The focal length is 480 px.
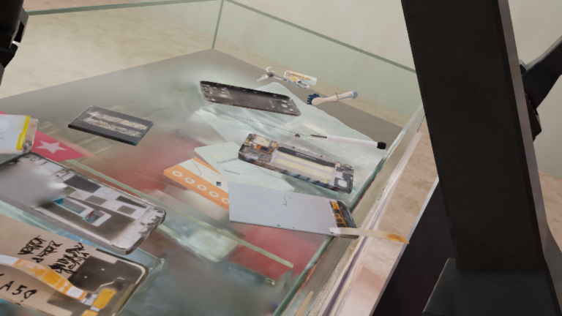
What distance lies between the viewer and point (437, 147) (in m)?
0.203

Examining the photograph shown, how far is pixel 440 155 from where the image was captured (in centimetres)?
20.3

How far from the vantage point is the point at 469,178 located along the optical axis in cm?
20.0

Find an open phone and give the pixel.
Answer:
(271, 154)

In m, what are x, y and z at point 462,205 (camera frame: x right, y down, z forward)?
(0.077, 0.020, 0.204)

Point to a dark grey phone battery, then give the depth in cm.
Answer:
[115, 127], 53.3 cm

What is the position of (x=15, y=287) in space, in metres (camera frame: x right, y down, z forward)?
(-0.175, 0.085, 0.316)

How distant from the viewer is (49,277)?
0.321 m

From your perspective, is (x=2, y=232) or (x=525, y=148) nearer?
(x=525, y=148)

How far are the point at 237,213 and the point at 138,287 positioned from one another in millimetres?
132

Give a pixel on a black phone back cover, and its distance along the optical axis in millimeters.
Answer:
(212, 93), 705 millimeters

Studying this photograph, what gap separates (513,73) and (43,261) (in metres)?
0.320

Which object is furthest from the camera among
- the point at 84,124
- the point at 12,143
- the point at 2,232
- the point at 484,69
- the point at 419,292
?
the point at 419,292

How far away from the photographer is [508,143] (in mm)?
188

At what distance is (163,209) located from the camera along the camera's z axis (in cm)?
42.4

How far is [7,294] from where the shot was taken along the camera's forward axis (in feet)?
1.016

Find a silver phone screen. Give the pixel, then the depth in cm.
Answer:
[334, 214], 50.2 cm

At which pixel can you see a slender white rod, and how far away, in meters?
(375, 145), 0.685 meters

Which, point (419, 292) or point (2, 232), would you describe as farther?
point (419, 292)

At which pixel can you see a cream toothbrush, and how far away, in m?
(352,93), 0.851 m

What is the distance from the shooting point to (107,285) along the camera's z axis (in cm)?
33.8

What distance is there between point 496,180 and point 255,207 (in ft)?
0.994

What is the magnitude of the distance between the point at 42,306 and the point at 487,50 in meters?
0.298
